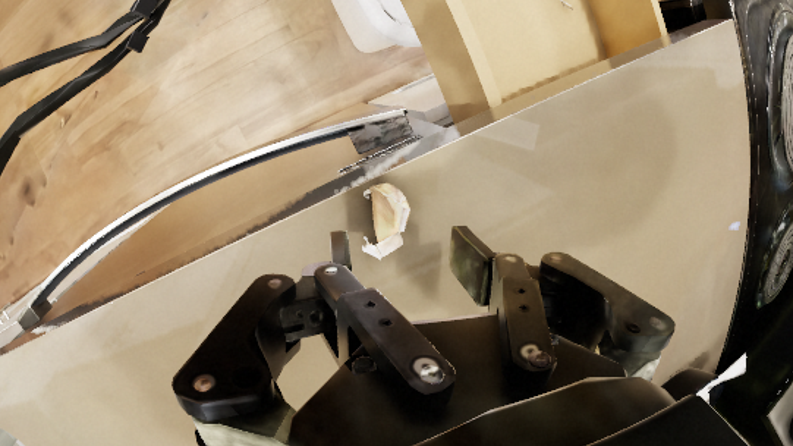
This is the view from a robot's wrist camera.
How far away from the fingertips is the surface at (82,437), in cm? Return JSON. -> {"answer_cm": 41.8}
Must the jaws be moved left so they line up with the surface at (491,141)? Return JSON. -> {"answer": false}
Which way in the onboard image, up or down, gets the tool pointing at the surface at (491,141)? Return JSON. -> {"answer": "up"}
